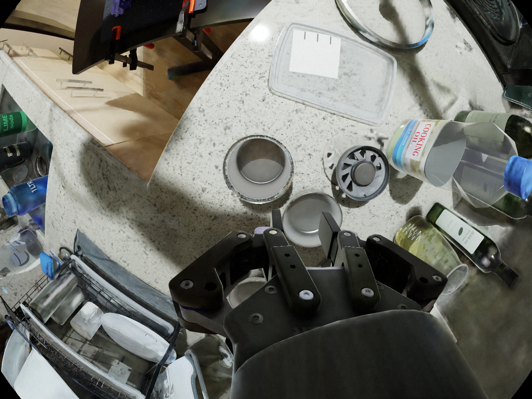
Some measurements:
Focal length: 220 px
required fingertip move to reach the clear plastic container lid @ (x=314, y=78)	right: 2.2 inches, up: 6.3 inches and forward: 8.8 inches
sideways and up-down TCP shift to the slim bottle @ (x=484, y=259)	right: 13.6 inches and down: 3.8 inches
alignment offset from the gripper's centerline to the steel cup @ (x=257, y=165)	left: 1.7 inches and up: 0.1 inches
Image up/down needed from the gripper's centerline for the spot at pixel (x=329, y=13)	up
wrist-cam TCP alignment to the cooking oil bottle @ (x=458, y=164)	right: 7.9 inches and up: 2.0 inches
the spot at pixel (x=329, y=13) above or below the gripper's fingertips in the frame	above
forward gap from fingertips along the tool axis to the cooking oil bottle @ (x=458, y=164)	1.2 inches
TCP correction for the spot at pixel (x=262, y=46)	left: 1.3 inches and up: 8.6 inches
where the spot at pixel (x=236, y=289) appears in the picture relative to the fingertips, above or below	below
